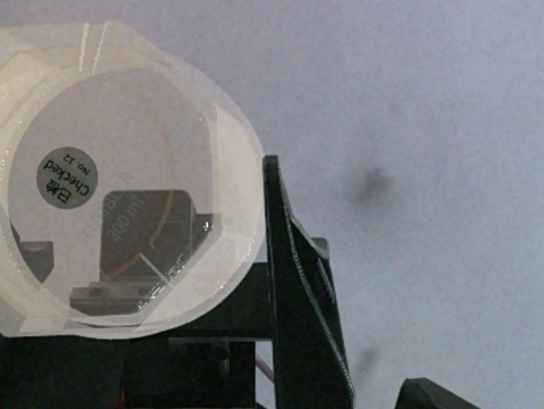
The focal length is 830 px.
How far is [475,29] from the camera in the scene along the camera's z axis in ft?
2.867

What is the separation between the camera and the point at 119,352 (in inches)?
11.11

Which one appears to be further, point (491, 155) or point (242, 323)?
point (491, 155)

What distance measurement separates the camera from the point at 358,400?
855 mm

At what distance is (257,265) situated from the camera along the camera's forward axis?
0.338 metres

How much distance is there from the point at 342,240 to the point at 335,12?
23.4 cm

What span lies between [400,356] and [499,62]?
0.317 meters

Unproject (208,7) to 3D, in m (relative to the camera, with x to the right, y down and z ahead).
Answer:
(-0.066, -0.204, 0.852)

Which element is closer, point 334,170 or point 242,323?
point 242,323

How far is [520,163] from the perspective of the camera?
874mm

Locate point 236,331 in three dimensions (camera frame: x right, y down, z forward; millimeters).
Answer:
(-13, 44, 295)

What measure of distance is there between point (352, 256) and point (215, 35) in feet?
0.873

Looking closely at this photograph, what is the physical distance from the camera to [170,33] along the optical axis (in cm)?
84.8

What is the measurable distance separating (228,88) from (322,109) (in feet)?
0.324

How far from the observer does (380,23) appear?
866mm

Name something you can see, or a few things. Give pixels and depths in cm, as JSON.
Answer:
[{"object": "clear cup", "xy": [49, 240], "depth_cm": 16.7}]

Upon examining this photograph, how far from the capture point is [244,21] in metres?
0.854
